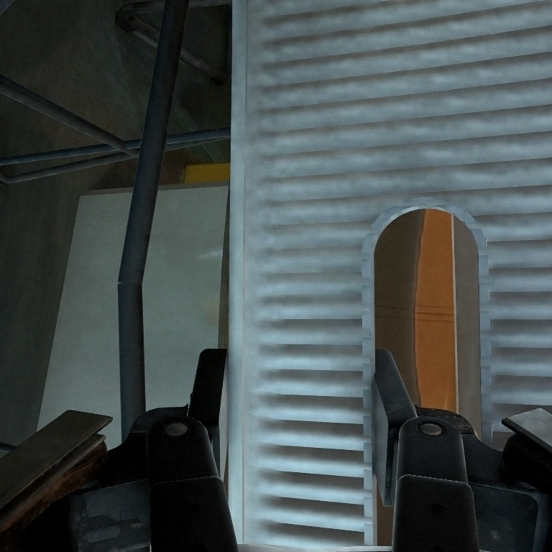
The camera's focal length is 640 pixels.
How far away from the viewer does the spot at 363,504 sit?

approx. 15.3 cm

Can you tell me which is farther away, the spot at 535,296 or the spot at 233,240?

the spot at 233,240

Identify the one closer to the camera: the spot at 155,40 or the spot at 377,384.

the spot at 377,384

